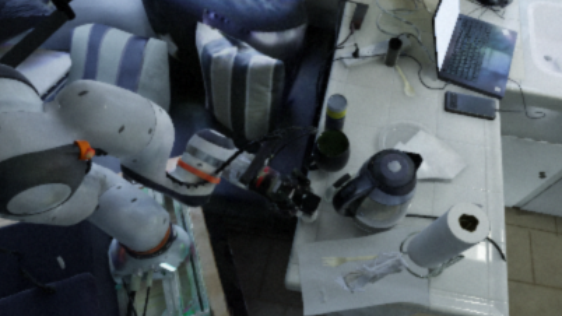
the glass electric kettle @ (387, 185) width, estimated - 0.153 m.
3D distance between the black laptop @ (459, 62) and the striped pillow @ (250, 105) - 0.794 m.
distance camera to the clear plastic lid @ (403, 129) - 1.160 m.
the glass electric kettle @ (387, 185) vs the black laptop @ (459, 62) closest - The glass electric kettle.
front-most of the paper sheet @ (329, 298), the striped pillow @ (250, 105) - The paper sheet.
